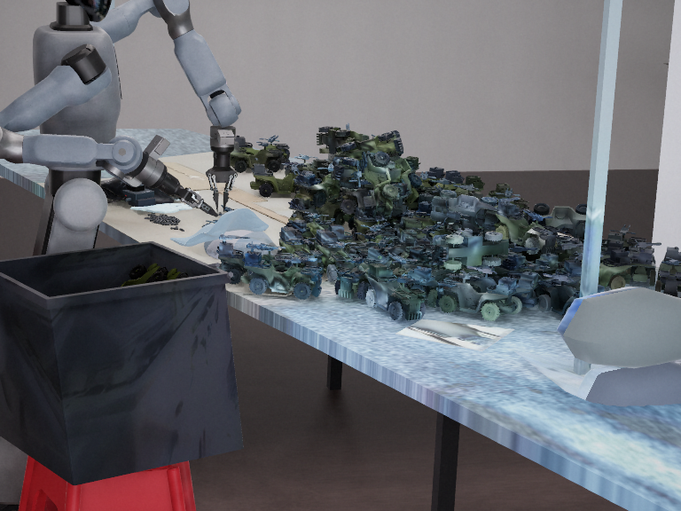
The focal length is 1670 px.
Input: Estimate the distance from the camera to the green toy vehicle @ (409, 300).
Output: 3.97 m
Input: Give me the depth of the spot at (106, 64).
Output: 4.40 m
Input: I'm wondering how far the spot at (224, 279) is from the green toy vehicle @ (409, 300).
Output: 0.44 m
